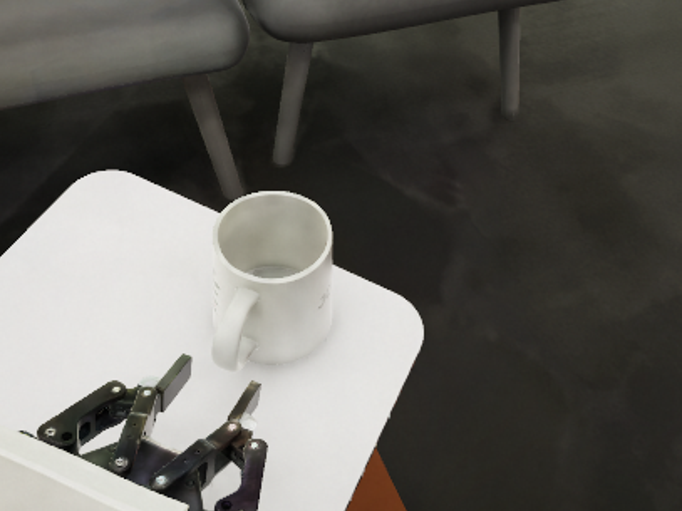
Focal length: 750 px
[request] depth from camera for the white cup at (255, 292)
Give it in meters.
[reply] 0.53
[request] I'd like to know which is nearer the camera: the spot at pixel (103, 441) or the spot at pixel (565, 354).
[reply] spot at pixel (103, 441)
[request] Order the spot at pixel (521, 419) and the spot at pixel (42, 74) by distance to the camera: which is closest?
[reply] spot at pixel (42, 74)
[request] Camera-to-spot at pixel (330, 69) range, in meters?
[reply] 1.83
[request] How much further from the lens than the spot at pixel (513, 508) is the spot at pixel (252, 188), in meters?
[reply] 0.38
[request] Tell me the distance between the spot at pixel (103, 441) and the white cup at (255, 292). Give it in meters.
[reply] 0.16
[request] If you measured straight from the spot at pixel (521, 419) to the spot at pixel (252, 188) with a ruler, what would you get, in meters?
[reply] 0.71
